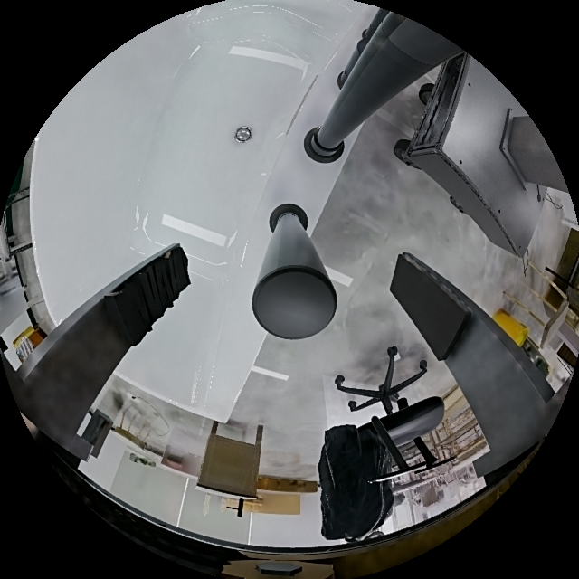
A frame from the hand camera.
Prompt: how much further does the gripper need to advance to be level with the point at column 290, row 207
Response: 15.6 cm

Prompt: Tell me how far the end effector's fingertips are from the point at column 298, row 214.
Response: 15.6 cm

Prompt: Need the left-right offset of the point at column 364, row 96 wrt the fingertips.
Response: right 3.2 cm

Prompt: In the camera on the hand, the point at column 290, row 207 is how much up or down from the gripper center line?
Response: up 0.9 cm

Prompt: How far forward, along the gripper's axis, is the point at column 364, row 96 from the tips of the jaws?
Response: 1.2 cm

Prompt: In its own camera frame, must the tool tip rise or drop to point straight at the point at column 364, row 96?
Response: up

